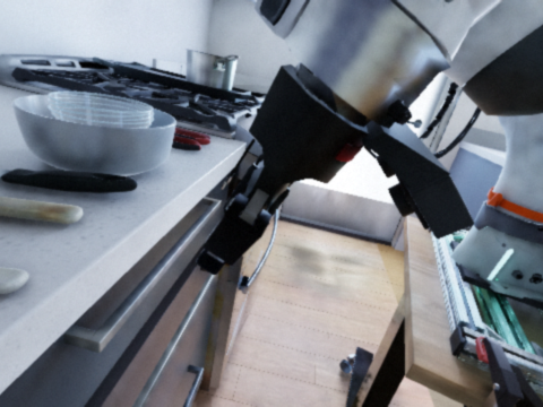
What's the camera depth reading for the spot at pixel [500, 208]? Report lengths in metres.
0.559 m.
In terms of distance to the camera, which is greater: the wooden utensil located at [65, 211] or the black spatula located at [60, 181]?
The black spatula.
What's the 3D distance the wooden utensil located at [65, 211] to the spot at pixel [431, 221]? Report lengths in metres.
0.286 m.
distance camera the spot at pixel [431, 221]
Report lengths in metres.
0.160 m.
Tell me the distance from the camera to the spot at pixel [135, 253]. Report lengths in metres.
0.284 m.
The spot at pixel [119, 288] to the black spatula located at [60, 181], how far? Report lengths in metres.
0.126 m.
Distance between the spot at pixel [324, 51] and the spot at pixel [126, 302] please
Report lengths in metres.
0.283 m.
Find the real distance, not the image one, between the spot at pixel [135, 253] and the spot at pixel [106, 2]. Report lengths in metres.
1.141 m.
